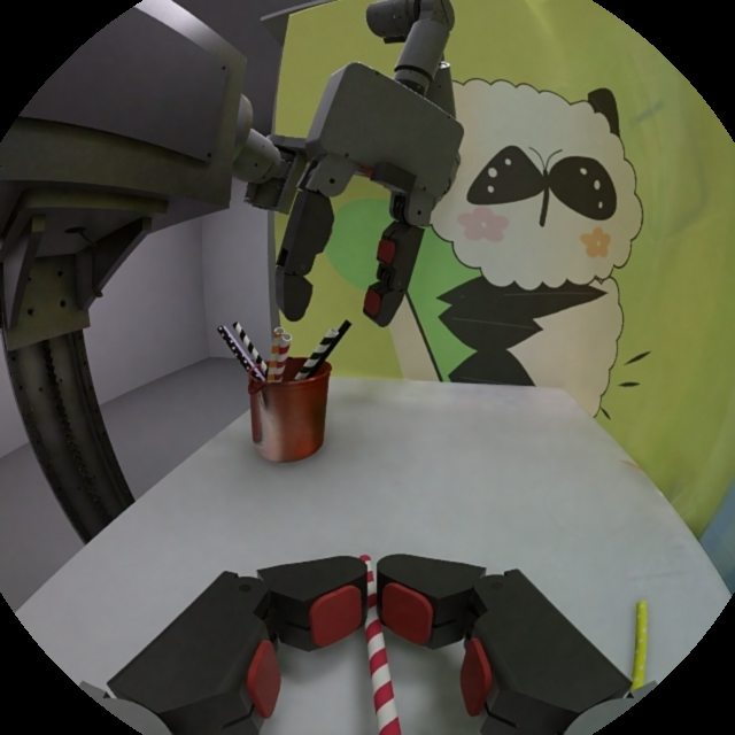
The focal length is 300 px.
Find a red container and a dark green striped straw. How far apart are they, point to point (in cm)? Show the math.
Red container: at (294, 417), depth: about 31.7 cm
Dark green striped straw: at (304, 373), depth: about 31.0 cm
Gap in the image plane: about 5.0 cm
Depth gap = 31.7 - 31.0 = 0.7 cm
Distance = sqrt(gap in the image plane^2 + depth gap^2) = sqrt(5.0^2 + 0.7^2) = 5.0 cm
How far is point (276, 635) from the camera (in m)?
0.099
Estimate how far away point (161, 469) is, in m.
1.346
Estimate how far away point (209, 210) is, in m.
0.283
